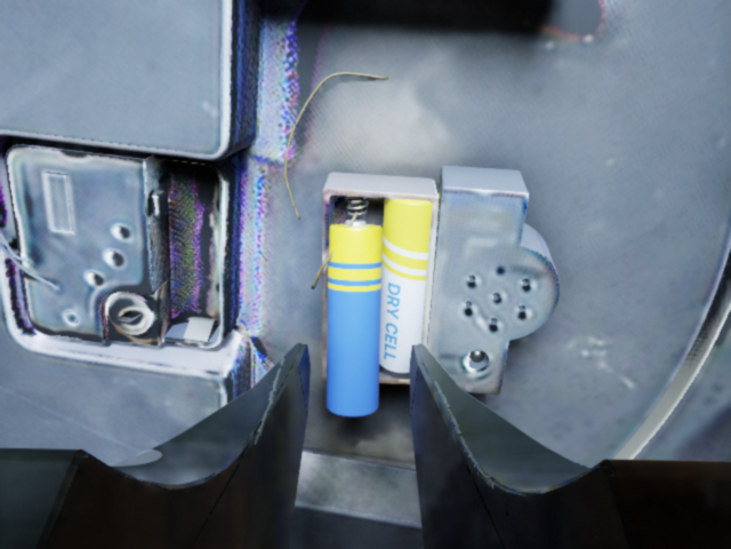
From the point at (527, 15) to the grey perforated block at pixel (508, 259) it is 0.06 m.
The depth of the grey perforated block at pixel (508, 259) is 0.14 m.
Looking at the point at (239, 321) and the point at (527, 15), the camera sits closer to the point at (527, 15).
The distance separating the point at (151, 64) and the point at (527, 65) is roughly 0.09 m.
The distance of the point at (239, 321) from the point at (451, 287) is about 0.07 m.
